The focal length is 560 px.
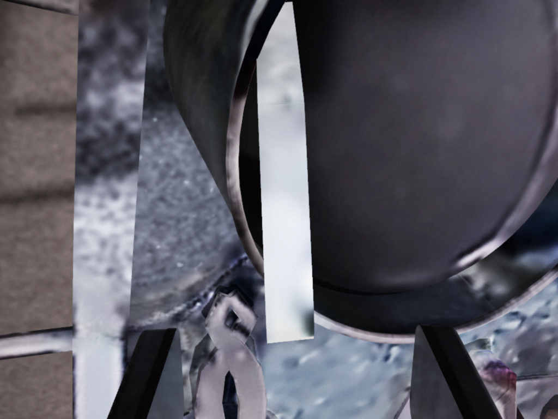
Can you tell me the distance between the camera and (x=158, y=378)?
0.306ft

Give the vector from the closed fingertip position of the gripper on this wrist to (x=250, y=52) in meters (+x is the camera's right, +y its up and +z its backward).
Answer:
(-0.013, 0.082, -0.067)

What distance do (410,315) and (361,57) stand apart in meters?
0.13

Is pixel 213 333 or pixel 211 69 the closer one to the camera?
pixel 211 69

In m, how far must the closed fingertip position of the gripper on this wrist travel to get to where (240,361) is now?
0.35

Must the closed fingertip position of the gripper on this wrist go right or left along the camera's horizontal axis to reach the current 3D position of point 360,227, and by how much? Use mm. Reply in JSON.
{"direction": "right", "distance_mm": 36}

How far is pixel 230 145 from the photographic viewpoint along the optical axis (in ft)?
0.65

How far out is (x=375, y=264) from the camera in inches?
11.38

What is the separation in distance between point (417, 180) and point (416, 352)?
17.2cm

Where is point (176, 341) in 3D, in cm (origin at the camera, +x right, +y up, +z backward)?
(-2.0, -2.5, -10.9)

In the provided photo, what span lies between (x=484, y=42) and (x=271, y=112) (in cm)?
13.0

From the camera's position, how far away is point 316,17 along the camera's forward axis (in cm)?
22.1

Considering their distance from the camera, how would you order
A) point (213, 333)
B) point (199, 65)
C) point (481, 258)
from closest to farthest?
point (199, 65)
point (481, 258)
point (213, 333)

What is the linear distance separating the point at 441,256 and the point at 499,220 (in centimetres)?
3.7

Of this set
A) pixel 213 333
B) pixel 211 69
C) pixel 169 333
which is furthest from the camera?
pixel 213 333

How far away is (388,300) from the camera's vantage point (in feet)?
0.97

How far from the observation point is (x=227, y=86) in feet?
0.67

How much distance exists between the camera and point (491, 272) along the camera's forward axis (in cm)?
30.1

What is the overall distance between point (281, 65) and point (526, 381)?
57.8 centimetres

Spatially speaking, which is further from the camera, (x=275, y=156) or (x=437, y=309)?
(x=437, y=309)

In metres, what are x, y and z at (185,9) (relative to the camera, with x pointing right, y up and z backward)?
(-0.048, 0.104, -0.293)

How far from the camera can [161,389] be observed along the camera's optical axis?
94mm

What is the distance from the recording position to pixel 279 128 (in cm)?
17.0

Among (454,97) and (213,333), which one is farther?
(213,333)

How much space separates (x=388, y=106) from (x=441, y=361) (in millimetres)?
170

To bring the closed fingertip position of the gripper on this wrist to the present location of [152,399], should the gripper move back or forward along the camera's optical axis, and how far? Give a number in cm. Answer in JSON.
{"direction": "back", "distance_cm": 2.8}

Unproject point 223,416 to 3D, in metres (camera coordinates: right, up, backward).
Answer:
(-0.045, -0.169, -0.460)
